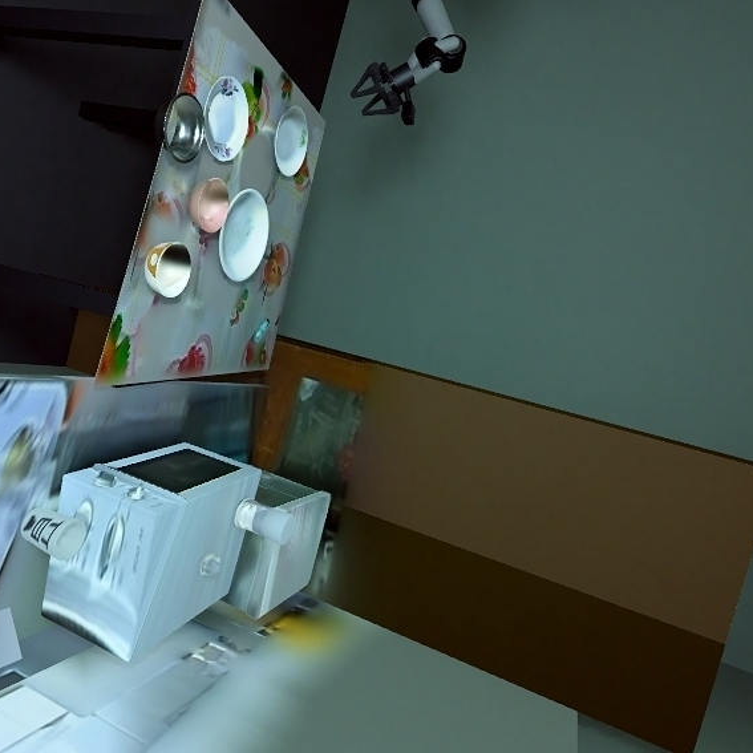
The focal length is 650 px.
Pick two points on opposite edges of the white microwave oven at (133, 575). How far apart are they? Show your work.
Real span: about 44.5 cm
Opposite edges: (112, 654), (170, 446)
Span in pixels = sqrt((170 - 112)^2 + (654 - 446)^2) = 216 px
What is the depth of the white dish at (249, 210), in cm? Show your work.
Real span: about 20.8 cm
Opposite edges: (243, 189), (243, 279)
Span in pixels = 279 - 189 = 90 px
Distance = focal length * real span / span in pixels = 650 * 20.8 / 90 = 150.2 cm
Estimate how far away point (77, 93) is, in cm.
200.9
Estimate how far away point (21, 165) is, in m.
1.896
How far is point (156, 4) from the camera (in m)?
2.207
